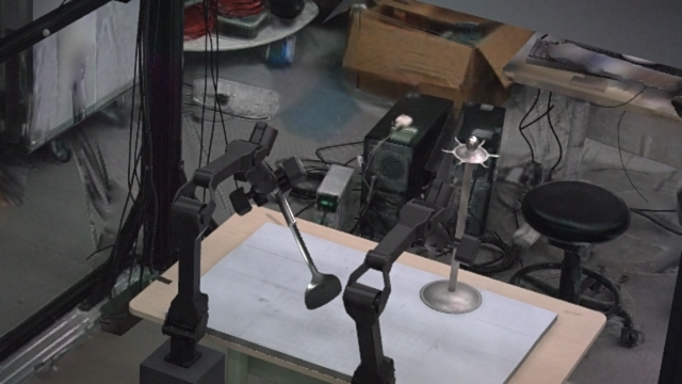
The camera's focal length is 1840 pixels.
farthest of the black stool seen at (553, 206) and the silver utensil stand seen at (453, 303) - the black stool
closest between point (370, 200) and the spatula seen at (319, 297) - the spatula seen at (319, 297)
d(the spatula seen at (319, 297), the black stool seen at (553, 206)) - 130 centimeters
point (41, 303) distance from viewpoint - 548 centimeters
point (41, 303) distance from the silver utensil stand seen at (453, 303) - 159 centimeters
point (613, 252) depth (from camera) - 596 centimeters
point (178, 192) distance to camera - 397 centimeters
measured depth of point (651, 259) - 594 centimeters
